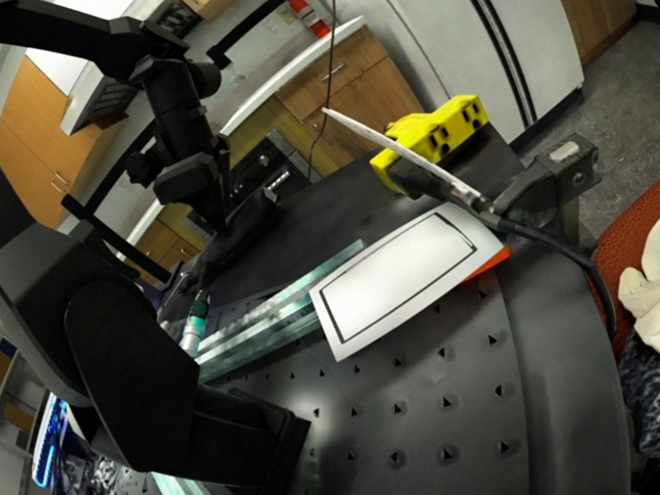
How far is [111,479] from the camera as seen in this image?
205 mm

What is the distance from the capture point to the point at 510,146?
103.7cm

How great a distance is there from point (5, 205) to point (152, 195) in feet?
6.28

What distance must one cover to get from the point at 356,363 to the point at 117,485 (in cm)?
40.1

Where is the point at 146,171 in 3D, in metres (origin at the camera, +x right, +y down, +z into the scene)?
(-0.200, -0.083, 0.258)

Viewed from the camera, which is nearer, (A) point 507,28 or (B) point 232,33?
(B) point 232,33

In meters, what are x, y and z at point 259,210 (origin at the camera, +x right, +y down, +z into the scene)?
(-0.087, -0.045, 0.339)

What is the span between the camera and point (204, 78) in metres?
0.28

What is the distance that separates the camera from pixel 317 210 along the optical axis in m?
0.31

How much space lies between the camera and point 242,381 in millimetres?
203

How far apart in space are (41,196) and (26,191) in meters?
0.16

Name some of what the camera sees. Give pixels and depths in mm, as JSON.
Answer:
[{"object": "refrigerator door", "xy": [529, 2], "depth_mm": 627}, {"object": "black cord", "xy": [551, 240], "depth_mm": 98}]

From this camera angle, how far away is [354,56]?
890 mm

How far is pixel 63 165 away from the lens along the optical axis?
1.04 meters

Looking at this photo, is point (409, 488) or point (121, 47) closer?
point (409, 488)

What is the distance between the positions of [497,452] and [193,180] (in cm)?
28.5

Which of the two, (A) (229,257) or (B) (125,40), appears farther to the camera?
(A) (229,257)

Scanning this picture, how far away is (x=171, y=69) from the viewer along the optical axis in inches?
8.83
